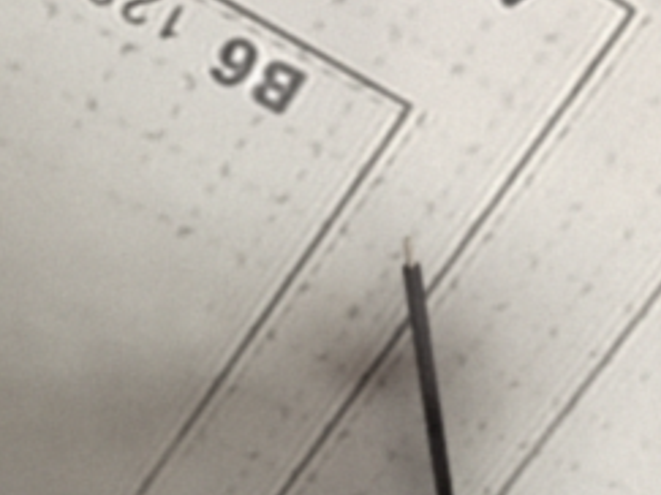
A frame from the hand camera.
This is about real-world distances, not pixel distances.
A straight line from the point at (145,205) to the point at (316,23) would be 0.04 metres long.
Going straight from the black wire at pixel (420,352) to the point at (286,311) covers 0.03 metres.
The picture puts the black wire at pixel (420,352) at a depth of 0.16 metres.
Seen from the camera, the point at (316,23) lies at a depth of 0.16 metres.
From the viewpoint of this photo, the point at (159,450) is 0.19 metres away.
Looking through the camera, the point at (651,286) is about 0.20 metres away.
